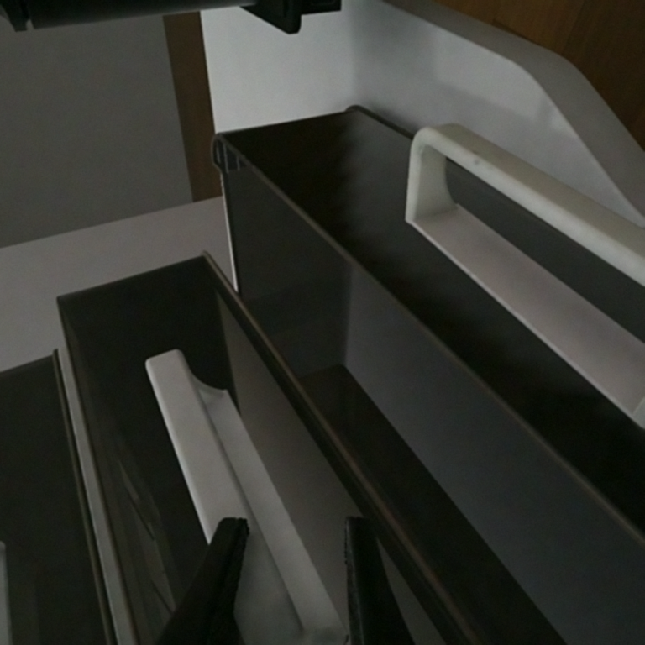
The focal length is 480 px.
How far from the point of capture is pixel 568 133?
16.8 centimetres

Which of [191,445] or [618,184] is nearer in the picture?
[191,445]

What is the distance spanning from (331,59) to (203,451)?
247 millimetres

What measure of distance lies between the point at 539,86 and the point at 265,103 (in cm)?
26.5

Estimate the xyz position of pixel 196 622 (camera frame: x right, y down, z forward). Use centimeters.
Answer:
(-2.3, 5.4, 8.5)

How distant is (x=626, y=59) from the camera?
32.28 inches

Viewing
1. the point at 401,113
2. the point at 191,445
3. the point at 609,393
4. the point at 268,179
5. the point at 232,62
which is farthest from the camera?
the point at 232,62

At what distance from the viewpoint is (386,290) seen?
13.9cm

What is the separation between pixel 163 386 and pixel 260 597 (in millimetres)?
70

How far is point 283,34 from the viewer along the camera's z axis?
32.4cm

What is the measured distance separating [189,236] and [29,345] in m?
0.40

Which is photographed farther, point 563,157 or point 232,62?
point 232,62

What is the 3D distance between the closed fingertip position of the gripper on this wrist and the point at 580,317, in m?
0.09

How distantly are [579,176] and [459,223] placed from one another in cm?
4.7

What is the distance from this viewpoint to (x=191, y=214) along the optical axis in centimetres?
114.5

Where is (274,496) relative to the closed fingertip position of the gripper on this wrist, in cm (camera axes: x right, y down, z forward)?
(-0.9, 0.6, 4.1)

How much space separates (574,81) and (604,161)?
3.7cm

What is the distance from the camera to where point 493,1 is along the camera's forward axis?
1.01 meters

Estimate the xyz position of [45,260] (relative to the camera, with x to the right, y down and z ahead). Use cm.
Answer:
(-58.4, -13.0, 100.9)

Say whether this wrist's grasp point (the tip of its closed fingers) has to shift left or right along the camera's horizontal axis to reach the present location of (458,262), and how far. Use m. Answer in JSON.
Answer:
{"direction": "right", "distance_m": 0.049}

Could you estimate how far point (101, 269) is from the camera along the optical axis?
1.00m

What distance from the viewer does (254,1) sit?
184 mm

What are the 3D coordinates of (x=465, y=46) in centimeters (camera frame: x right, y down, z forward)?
(5.8, -11.2, 19.4)

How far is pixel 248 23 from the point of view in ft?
1.20

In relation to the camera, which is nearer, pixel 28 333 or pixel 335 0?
pixel 335 0

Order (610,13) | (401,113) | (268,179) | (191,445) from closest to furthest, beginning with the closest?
(191,445)
(268,179)
(401,113)
(610,13)

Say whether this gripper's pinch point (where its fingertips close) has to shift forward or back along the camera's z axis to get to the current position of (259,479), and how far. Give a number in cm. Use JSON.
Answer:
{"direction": "forward", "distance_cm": 4.6}
